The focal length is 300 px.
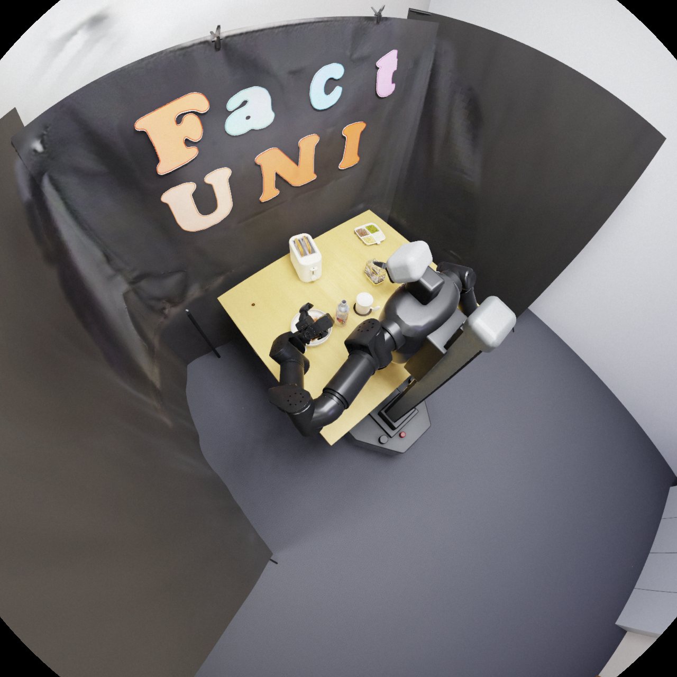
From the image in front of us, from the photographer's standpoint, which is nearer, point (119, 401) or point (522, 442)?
point (119, 401)

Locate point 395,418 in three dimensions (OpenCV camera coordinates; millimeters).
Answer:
(319, 449, 1632)

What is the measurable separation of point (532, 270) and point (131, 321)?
2696 millimetres

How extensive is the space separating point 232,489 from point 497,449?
197.7 cm

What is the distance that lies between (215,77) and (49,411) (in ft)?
3.96

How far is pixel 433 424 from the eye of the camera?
209.2cm

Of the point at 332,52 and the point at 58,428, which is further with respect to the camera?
the point at 332,52

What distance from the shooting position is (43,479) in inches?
15.68

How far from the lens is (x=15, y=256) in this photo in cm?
53.9

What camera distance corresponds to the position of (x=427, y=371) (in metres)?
1.03

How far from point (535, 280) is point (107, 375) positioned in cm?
277.7

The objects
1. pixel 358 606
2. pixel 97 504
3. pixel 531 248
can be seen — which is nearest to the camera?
pixel 97 504

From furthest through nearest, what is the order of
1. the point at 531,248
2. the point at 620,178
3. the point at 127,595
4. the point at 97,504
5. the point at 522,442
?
the point at 522,442 → the point at 531,248 → the point at 620,178 → the point at 97,504 → the point at 127,595

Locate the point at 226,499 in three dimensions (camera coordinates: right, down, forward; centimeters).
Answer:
(-70.4, 101.3, 162.6)

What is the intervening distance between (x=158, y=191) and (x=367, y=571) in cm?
244.6

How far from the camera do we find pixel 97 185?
0.80m

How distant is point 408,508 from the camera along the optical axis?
1.81 m

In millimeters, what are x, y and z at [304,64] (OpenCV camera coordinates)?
(-141, -1133, 882)

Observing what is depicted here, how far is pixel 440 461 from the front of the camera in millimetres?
1969

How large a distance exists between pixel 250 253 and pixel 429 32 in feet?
5.59

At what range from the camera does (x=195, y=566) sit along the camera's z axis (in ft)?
2.51

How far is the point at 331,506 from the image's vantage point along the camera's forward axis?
5.911 feet

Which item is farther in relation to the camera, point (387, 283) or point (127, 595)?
point (387, 283)
